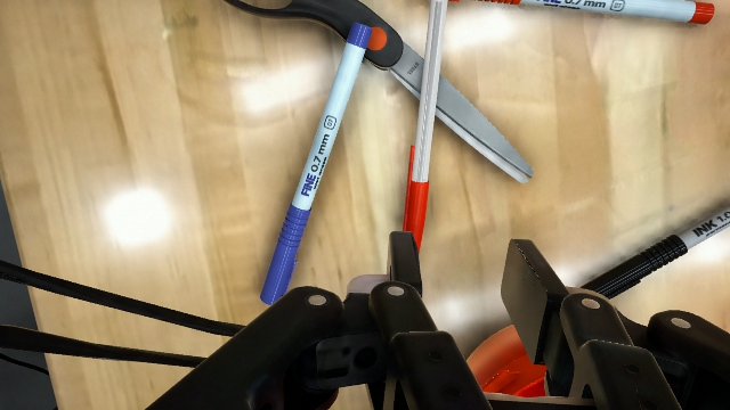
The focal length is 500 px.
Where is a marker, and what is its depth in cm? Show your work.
Location: (329, 120)
Opposite edges: (299, 208), (363, 25)
Size in the image = sqrt((363 - 299)^2 + (208 - 25)^2) = 194 px
Real size: about 8.8 cm
Distance from the camera = focal length * real size / size in the image = 500 * 8.8 / 194 = 22.7 cm
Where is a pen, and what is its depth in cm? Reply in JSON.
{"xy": [435, 51], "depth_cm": 22.4}
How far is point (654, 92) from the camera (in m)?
0.245
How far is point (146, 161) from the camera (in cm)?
25.2
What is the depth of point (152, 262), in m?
0.262
